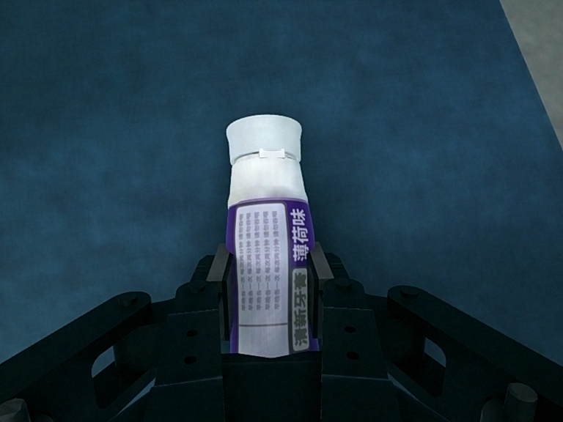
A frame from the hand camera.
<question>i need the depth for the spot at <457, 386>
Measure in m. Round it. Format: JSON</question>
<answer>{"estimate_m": 0.09}</answer>
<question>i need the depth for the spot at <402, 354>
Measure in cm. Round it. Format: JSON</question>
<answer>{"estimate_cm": 11}</answer>
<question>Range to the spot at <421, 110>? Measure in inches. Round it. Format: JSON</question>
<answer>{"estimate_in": 8}</answer>
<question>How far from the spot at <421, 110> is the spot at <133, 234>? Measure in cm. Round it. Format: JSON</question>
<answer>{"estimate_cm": 16}</answer>
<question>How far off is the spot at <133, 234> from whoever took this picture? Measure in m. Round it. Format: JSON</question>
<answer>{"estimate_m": 0.18}</answer>
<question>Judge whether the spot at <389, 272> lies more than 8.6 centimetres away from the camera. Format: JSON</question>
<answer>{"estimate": true}</answer>
